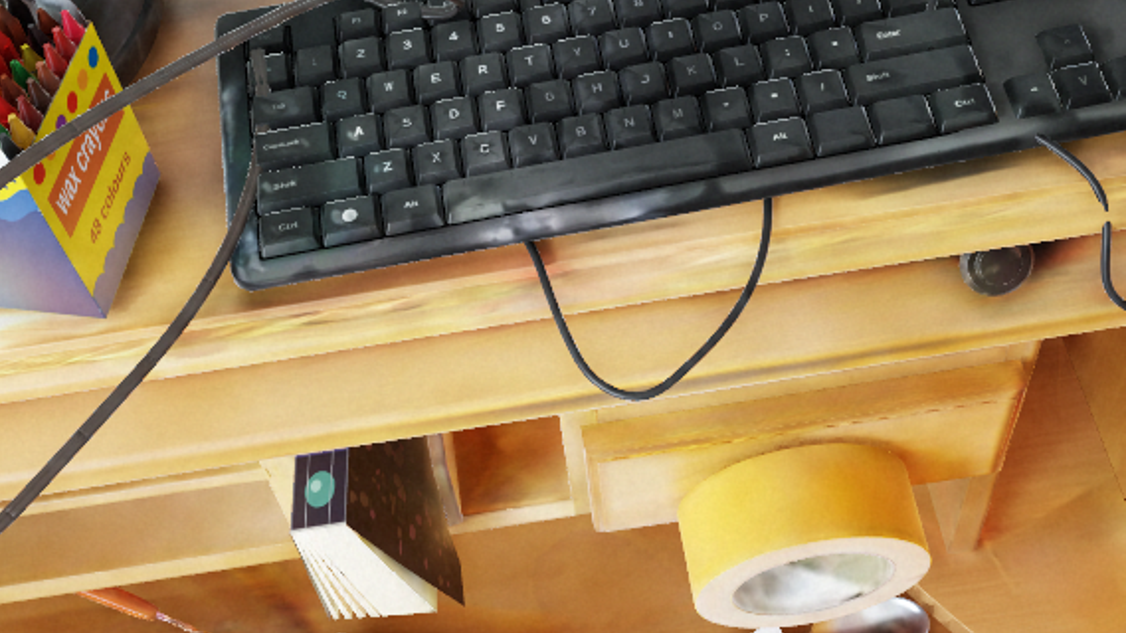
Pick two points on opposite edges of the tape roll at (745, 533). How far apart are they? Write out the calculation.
Real size ≈ 11.3 cm
Edges: (687, 558), (918, 512)
Size in the image = √((918 - 687)² + (558 - 512)²) = 236 px
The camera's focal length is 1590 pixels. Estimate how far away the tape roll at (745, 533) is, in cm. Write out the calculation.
Distance from the camera = focal length · real size / size in the image = 1590 · 11.3 / 236 = 76.1 cm
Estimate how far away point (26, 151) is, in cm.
51.5
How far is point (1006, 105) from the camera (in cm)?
59.5
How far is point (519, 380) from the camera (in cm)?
62.5
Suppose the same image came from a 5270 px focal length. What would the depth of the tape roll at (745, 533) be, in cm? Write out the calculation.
Distance from the camera = focal length · real size / size in the image = 5270 · 11.3 / 236 = 252.3 cm
